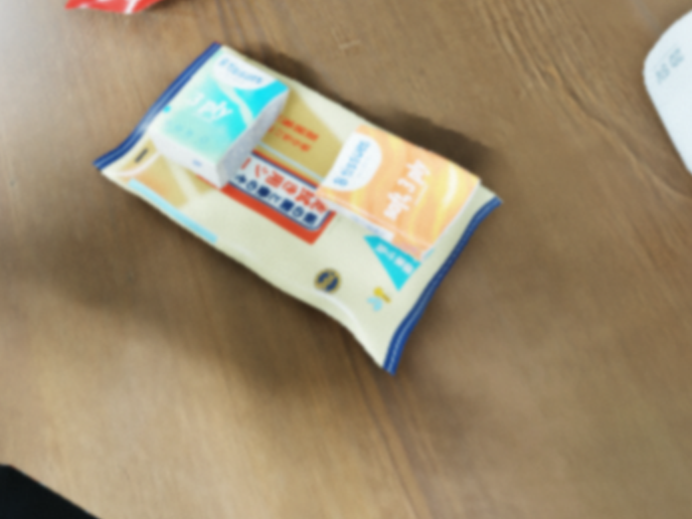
The estimated distance from the spot at pixel (569, 34) to the green tissue pack near (193, 132) is 26.0cm.
The distance between the lens and the green tissue pack near (193, 132) is 44.9cm.
The 3D distance between the spot at pixel (478, 317) and the spot at pixel (689, 156) comes to 15.7cm.
Of the two, the spot at pixel (478, 317) and the spot at pixel (569, 34), the one nearest the camera is the spot at pixel (478, 317).
The spot at pixel (669, 414) has a depth from the camera of 46.0cm.
